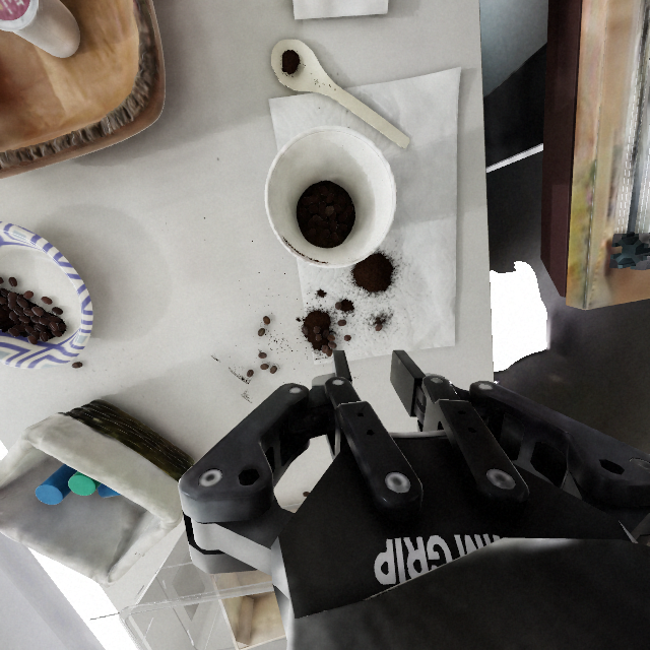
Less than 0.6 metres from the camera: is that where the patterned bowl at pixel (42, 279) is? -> Yes.
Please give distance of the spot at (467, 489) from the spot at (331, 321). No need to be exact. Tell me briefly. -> The distance is about 0.26 metres.
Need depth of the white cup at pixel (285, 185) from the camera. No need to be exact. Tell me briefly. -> Approximately 0.22 metres.
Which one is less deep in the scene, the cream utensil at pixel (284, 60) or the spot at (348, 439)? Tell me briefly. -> It's the spot at (348, 439).
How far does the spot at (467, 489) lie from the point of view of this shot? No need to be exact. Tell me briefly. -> Somewhere near 0.07 metres.
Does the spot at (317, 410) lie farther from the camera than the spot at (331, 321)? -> No.
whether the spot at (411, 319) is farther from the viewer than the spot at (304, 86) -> Yes.
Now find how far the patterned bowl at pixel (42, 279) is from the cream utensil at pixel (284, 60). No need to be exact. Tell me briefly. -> Estimated: 0.34 metres.
